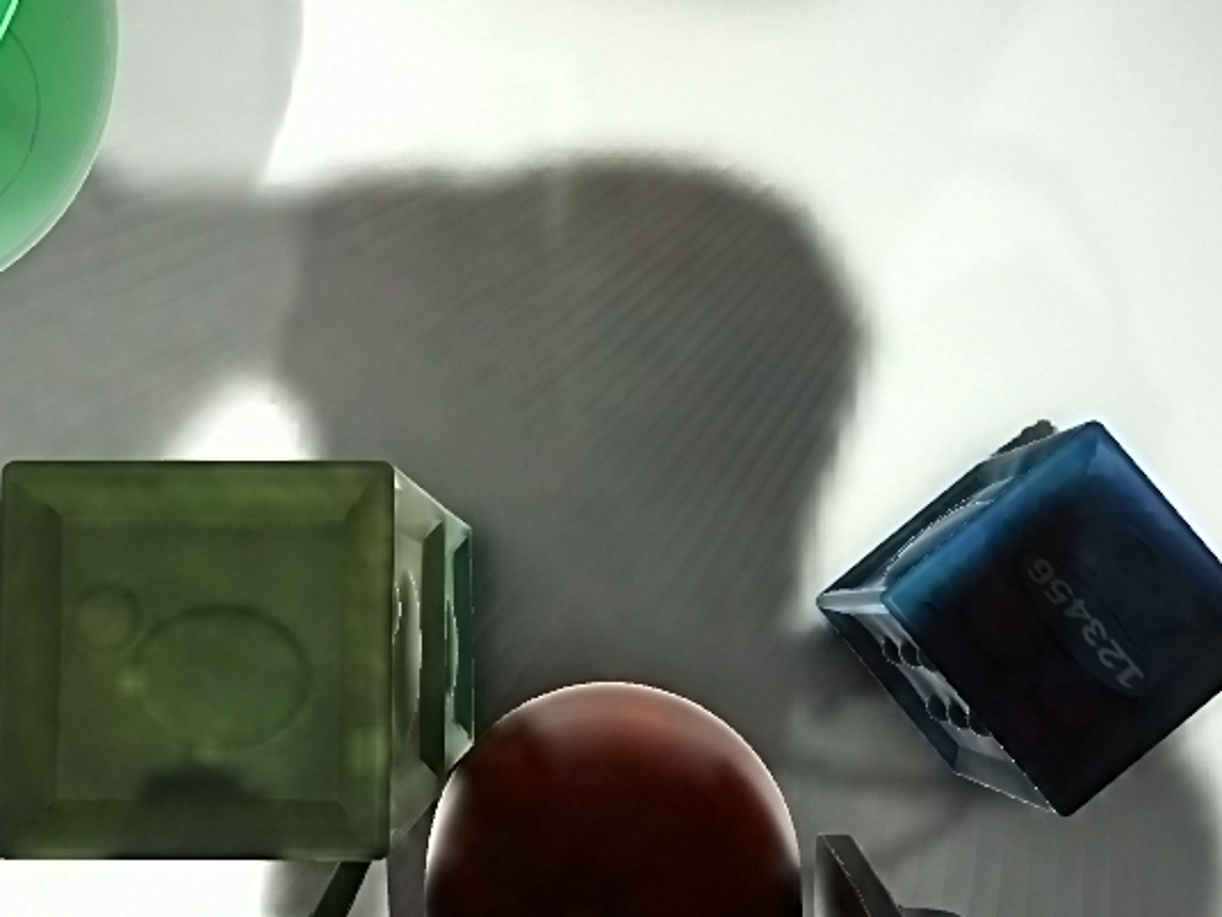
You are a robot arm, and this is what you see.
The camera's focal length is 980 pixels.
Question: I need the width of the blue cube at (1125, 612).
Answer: 7.5 cm

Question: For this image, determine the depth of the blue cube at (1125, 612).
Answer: 18.5 cm

